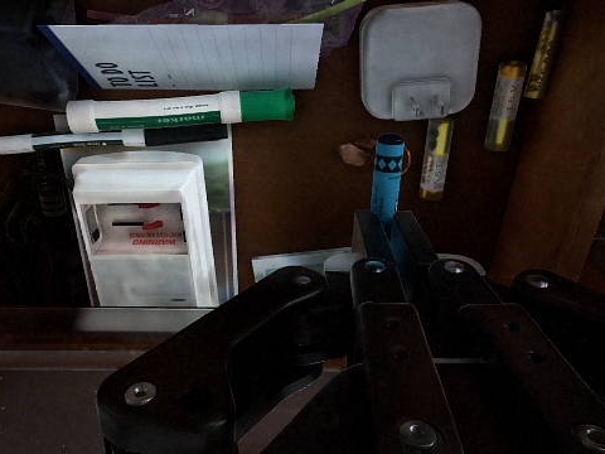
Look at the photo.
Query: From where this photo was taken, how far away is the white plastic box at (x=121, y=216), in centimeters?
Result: 29.6
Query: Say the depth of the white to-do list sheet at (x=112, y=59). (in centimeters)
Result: 25.5
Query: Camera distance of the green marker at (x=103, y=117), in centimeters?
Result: 27.4
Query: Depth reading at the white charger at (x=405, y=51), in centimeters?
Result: 26.9
